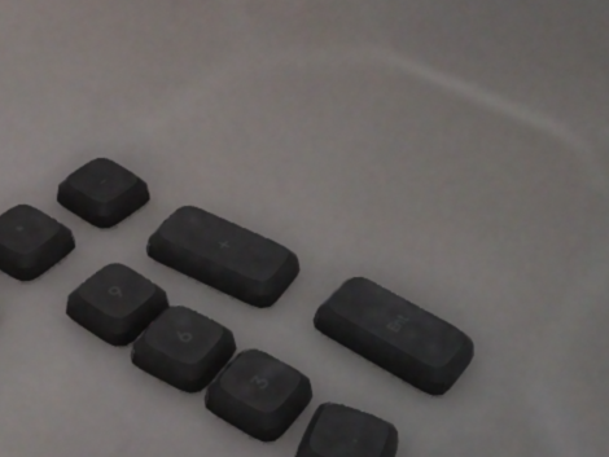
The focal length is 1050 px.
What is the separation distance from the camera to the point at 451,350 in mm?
232

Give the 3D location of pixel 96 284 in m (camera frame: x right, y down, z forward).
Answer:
(-0.047, 0.013, 0.238)

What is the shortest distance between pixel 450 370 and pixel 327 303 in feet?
0.10

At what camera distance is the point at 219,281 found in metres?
0.25

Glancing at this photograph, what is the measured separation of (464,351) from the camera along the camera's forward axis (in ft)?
0.77

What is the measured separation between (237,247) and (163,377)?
0.04 m

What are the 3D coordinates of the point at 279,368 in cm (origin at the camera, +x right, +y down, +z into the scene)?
(-0.5, 3.0, 22.4)

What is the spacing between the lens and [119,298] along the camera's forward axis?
0.24 meters

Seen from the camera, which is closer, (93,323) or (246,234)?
(93,323)

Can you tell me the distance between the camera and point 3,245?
0.24m

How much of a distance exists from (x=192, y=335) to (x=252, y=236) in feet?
0.11

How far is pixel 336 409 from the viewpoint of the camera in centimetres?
21.7

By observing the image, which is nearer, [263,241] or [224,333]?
[224,333]

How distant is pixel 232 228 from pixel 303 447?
0.07 metres

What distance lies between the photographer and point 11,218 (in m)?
0.25

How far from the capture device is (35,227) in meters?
0.25

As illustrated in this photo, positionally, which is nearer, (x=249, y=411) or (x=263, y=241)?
(x=249, y=411)

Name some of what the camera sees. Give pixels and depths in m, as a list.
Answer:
- wide keycap [443,359]: 0.229 m
